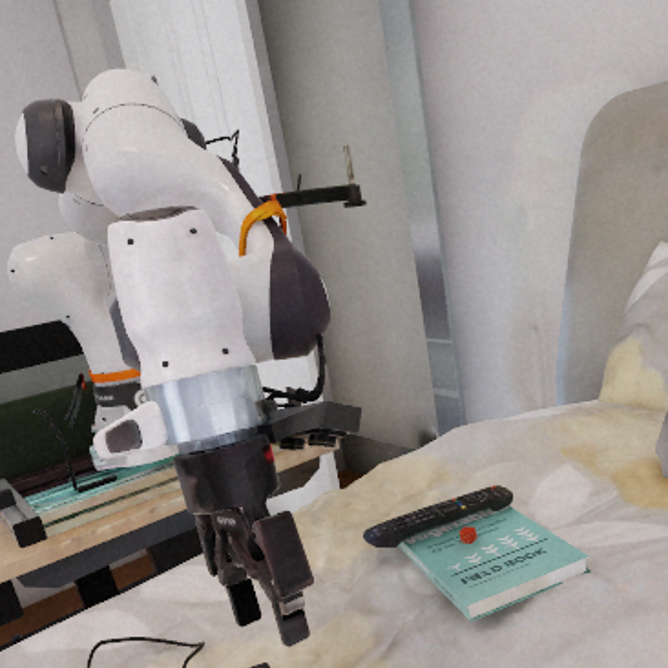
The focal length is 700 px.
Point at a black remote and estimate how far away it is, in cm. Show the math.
Position in the image: (457, 506)
Edges: (367, 542), (510, 492)
Size in the image = sqrt((510 - 367)^2 + (542 - 492)^2) = 151 px
Real size ≈ 21.2 cm
Depth = focal length * real size / size in the image = 700 * 21.2 / 151 = 98.3 cm
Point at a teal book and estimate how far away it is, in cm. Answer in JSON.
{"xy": [519, 550], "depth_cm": 86.3}
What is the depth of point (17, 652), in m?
0.869
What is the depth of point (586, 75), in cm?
175.4
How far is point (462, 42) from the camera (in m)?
1.991
